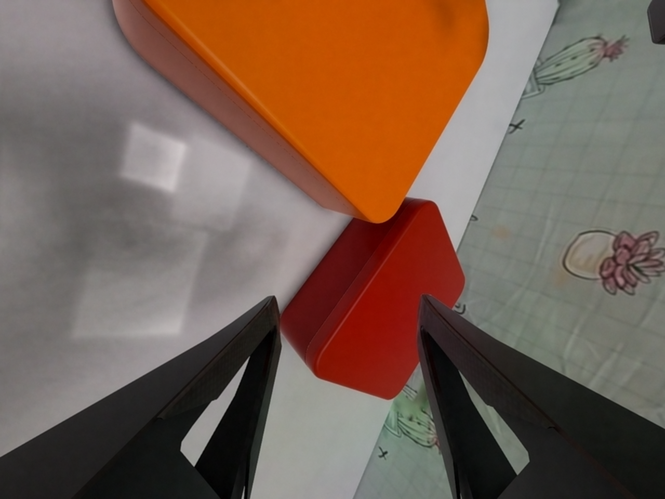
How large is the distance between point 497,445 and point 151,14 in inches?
6.83

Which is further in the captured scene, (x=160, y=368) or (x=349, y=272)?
(x=349, y=272)

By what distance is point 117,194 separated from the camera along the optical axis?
0.432 ft

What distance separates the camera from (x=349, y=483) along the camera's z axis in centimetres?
44.0

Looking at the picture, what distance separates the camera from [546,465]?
0.039 meters

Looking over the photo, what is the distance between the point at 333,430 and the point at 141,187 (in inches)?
15.16

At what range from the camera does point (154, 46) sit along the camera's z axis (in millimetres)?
101

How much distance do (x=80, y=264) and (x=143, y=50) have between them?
115 millimetres

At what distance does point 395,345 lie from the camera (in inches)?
9.69

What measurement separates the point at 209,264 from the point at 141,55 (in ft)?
0.395

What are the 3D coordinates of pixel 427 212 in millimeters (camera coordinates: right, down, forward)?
(83, -32, 208)

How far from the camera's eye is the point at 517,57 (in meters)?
0.346

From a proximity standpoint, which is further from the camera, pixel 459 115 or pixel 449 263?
pixel 459 115

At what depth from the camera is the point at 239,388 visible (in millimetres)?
82

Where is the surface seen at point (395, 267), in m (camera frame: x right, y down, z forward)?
(0.054, 0.015, 0.204)

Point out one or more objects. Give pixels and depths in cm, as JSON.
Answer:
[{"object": "red case lid", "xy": [391, 279], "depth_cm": 20.6}]

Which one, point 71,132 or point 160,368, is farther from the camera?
point 71,132

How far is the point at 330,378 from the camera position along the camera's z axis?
195 mm
